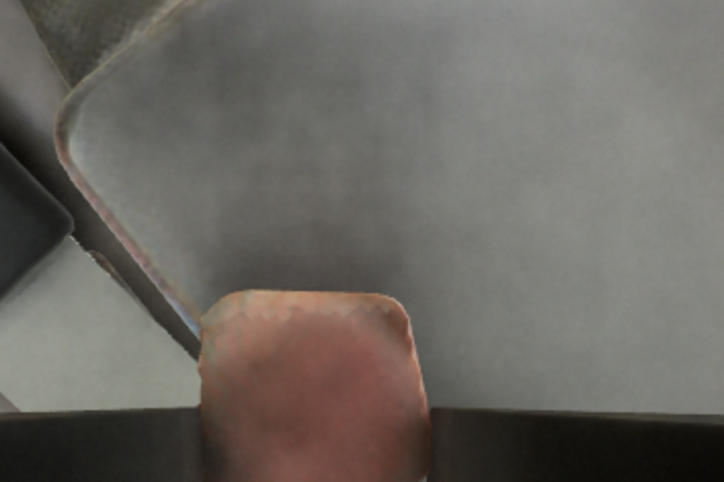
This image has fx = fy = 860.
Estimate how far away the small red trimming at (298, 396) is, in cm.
9.9
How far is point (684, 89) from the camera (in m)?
0.122
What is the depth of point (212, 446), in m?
0.100
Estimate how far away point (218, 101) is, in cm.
12.4
